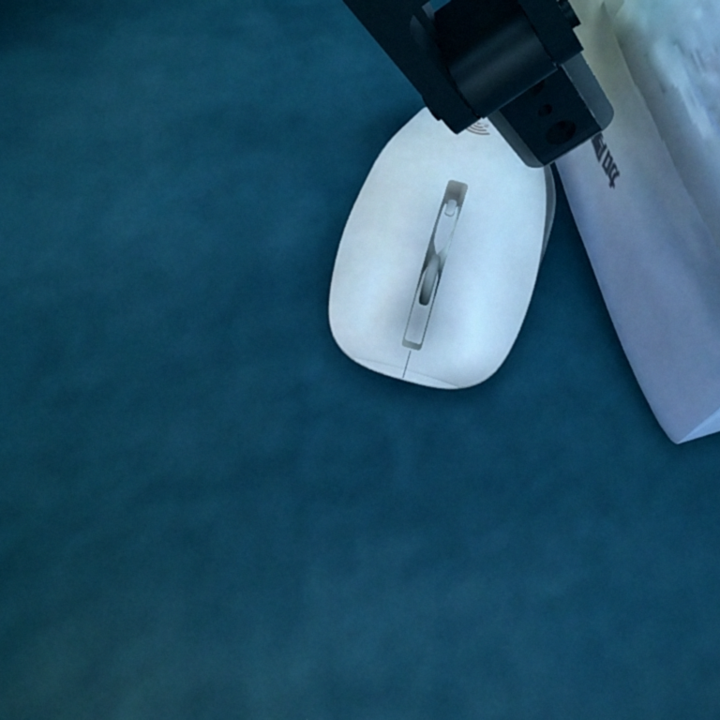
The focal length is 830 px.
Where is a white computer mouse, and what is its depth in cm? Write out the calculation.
Position in the image: (435, 242)
Endpoints: (347, 219), (536, 276)
Apparent span = sqrt((536 - 347)**2 + (276 - 219)**2) = 197 px
Real span ~ 5.9 cm
Depth = focal length * real span / apparent span = 830 * 5.9 / 197 = 24.9 cm
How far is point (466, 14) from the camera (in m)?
0.137
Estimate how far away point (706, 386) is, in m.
0.217
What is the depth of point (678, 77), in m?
0.190
